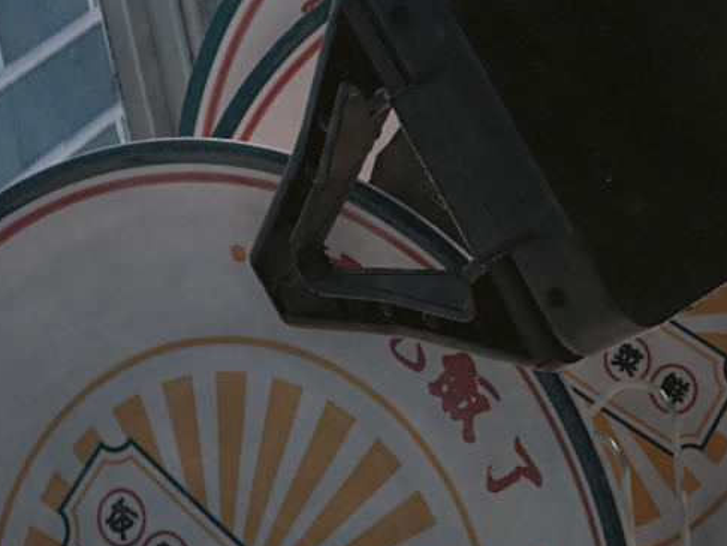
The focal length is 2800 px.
1. Where along the depth axis is pixel (100, 78), counting from the camera?
Looks like 1.152 meters.
2. Where along the depth axis is pixel (367, 117), counting from the camera?
Looks like 0.440 meters.
3. Where along the depth axis is pixel (510, 428), counting from the camera?
Looks like 0.477 meters.
4. Where along the depth axis is pixel (584, 264), counting from the camera?
Looks like 0.382 meters.
5. Where along the depth axis is pixel (494, 515), counting from the camera?
Looks like 0.483 meters.
